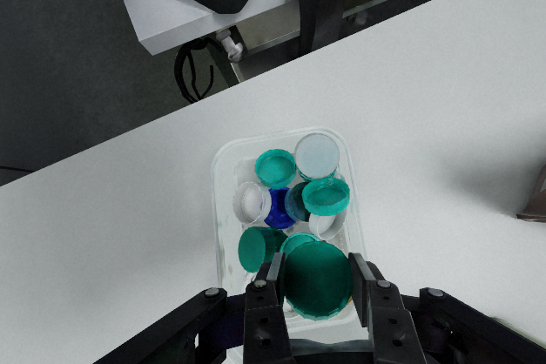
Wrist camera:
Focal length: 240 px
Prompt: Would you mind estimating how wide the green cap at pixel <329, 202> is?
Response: It's about 3.9 cm across.

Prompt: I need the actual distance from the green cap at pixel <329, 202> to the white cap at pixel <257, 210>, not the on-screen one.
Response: Approximately 7.1 cm.

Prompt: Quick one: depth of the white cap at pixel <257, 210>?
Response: The white cap at pixel <257, 210> sits about 22.7 cm away.

